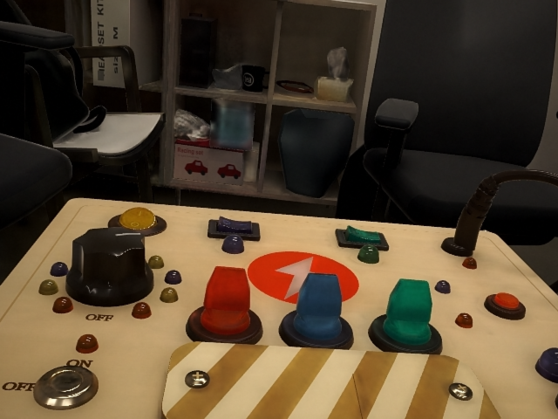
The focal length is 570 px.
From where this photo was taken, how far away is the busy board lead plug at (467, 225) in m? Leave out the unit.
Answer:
0.235
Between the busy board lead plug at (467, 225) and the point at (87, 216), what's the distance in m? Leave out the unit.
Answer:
0.156
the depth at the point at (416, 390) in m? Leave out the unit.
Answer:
0.145
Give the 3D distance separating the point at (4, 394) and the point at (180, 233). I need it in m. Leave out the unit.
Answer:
0.103
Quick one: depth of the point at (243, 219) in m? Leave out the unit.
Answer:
0.249
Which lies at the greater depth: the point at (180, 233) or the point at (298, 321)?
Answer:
point at (180, 233)
